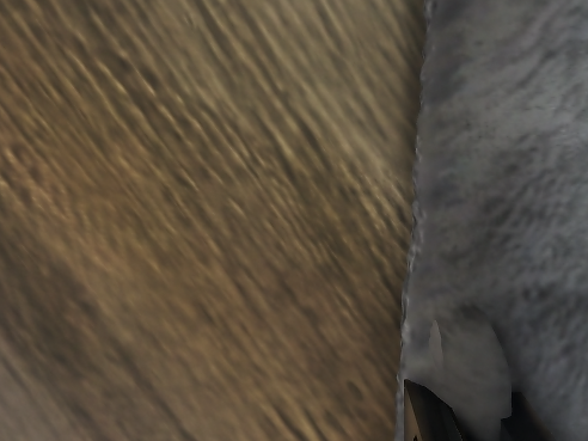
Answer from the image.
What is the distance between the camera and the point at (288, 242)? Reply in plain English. That's 17.1 cm.
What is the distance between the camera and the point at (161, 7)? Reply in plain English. That's 16.1 cm.
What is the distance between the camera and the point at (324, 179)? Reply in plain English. That's 16.7 cm.
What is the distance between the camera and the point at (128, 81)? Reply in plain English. That's 16.4 cm.
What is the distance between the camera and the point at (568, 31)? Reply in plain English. That's 13.6 cm.
